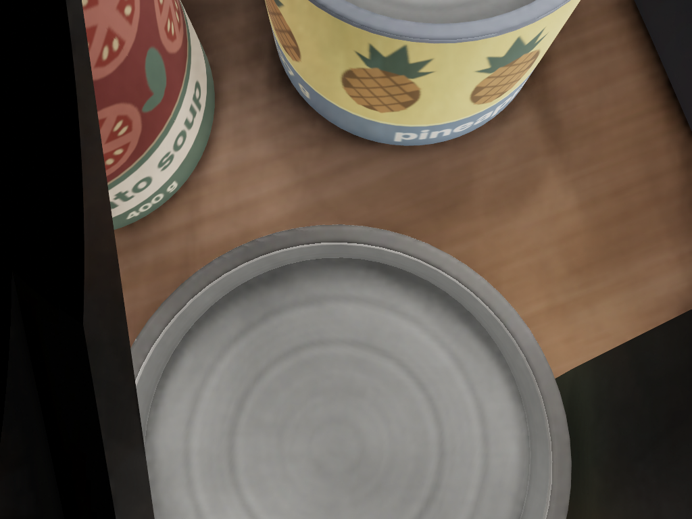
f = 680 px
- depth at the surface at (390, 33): 10 centimeters.
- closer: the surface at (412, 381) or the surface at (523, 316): The surface at (412, 381).
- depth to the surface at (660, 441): 7 centimeters.
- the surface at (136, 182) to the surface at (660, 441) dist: 10 centimeters.
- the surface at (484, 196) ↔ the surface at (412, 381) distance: 6 centimeters.
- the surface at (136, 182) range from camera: 13 centimeters.
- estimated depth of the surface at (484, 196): 15 centimeters.
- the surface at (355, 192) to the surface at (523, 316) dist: 5 centimeters.
